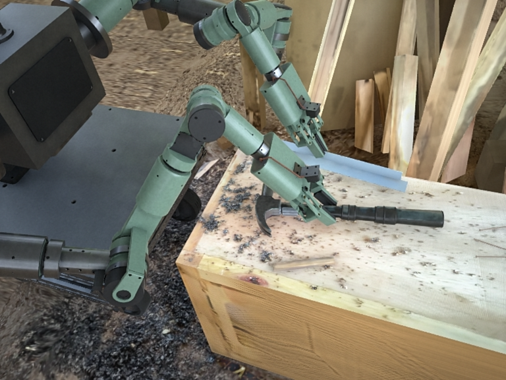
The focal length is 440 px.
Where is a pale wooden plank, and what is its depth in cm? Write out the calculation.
Pixel: (404, 74)
Endpoints: (391, 114), (414, 115)
Size in the image = √((414 − 391)² + (115 − 114)²) = 23 px
Real size ≈ 7.2 cm
Distance = focal length × real size / size in the image = 440 × 7.2 / 23 = 137.7 cm
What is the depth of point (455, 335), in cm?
72.4
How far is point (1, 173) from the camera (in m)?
0.844
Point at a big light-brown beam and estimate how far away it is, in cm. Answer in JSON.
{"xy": [435, 146], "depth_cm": 112.5}
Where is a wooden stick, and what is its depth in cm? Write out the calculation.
Pixel: (300, 265)
Endpoints: (273, 267), (334, 260)
Size in the image = √((334 − 273)² + (267 − 260)²) = 61 px
Real size ≈ 11.6 cm
Distance = focal length × real size / size in the image = 440 × 11.6 / 61 = 83.7 cm
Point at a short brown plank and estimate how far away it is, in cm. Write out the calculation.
Pixel: (362, 90)
Endpoints: (363, 150), (365, 79)
Size in the image = √((365 − 363)² + (150 − 79)²) = 71 px
Real size ≈ 25.6 cm
Distance = focal length × real size / size in the image = 440 × 25.6 / 71 = 158.6 cm
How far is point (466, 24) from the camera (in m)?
0.978
